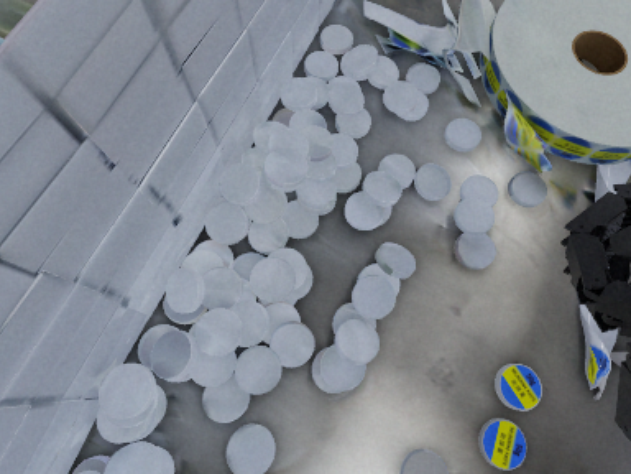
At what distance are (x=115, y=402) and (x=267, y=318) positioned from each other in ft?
0.543

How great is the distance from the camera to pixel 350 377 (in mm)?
453

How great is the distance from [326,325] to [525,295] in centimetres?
25.8

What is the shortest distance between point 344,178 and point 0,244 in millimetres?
378

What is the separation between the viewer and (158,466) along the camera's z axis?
407mm

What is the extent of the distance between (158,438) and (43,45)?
0.393 m

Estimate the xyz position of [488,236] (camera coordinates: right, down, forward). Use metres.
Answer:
(0.234, -0.001, 0.525)

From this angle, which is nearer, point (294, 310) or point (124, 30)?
point (124, 30)

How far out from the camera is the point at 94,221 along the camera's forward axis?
1.058 ft

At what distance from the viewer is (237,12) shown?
39.0cm

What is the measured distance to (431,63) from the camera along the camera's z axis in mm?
620

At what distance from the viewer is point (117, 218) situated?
348 millimetres

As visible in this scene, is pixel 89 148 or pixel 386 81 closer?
pixel 89 148

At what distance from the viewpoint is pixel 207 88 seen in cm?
39.5

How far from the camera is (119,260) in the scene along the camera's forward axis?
374 mm

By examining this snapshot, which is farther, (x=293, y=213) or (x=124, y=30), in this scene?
(x=293, y=213)

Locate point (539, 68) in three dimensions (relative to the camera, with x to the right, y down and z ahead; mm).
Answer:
(323, -242, 557)

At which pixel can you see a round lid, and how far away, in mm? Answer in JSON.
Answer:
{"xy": [391, 74], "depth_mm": 595}
